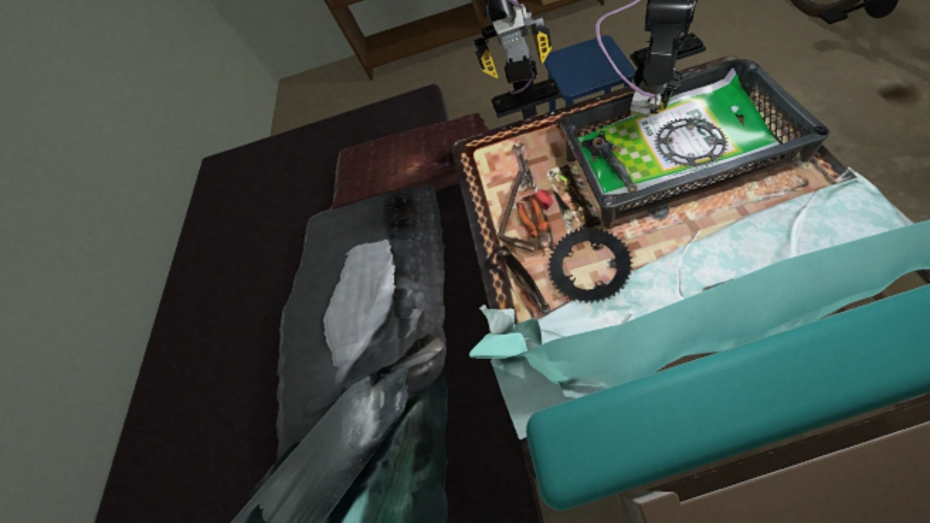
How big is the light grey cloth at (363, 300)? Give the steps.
Real size ≈ 35.0 cm
Endpoints: (340, 365), (386, 239)
Apparent size = √((386 - 340)² + (365 - 239)²) = 134 px
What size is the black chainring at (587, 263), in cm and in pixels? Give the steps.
Real size ≈ 17.5 cm
Endpoints: (555, 248), (626, 283)
Apparent size = √((626 - 555)² + (283 - 248)²) = 79 px
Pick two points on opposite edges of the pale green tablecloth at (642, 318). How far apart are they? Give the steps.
Real size ≈ 88.4 cm
Endpoints: (496, 374), (909, 219)
Apparent size = √((909 - 496)² + (374 - 219)²) = 441 px
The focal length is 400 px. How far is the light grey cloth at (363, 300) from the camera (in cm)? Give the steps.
Distance from the camera = focal length × real size / apparent size = 400 × 35.0 / 134 = 104.5 cm
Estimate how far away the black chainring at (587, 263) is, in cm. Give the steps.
Distance from the camera = focal length × real size / apparent size = 400 × 17.5 / 79 = 88.6 cm
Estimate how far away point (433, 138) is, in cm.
143.5
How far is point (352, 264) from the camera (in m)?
1.14
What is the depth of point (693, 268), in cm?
83.9
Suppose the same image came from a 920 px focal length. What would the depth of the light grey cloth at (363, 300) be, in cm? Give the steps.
Distance from the camera = focal length × real size / apparent size = 920 × 35.0 / 134 = 240.3 cm
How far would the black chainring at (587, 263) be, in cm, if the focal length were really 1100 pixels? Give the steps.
Distance from the camera = focal length × real size / apparent size = 1100 × 17.5 / 79 = 243.7 cm
